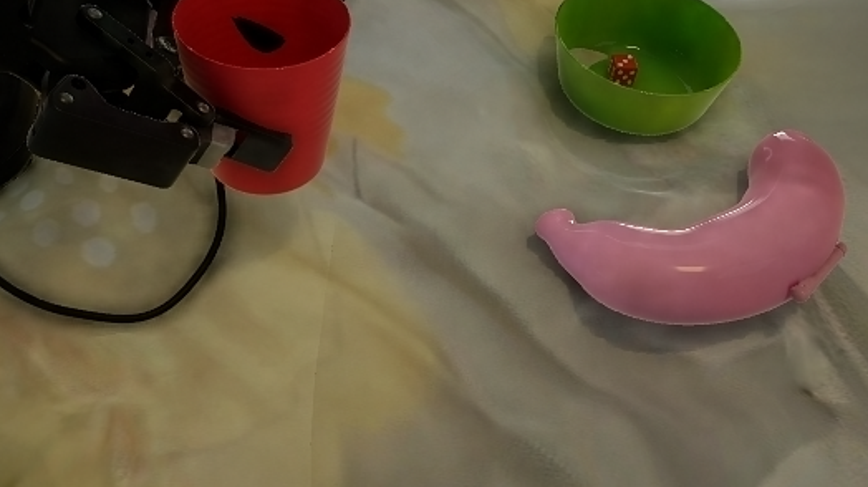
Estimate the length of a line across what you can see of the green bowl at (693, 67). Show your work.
True size ~ 12.0 cm
Edges: (556, 57), (742, 57)
Size in the image = 742 - 556 = 186 px
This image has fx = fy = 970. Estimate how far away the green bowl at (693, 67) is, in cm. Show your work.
Depth = focal length * true size / size in the image = 970 * 12.0 / 186 = 62.6 cm
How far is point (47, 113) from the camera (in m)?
0.35
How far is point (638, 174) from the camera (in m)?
0.59
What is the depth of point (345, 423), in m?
0.45
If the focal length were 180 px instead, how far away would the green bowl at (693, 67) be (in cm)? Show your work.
Depth = focal length * true size / size in the image = 180 * 12.0 / 186 = 11.6 cm
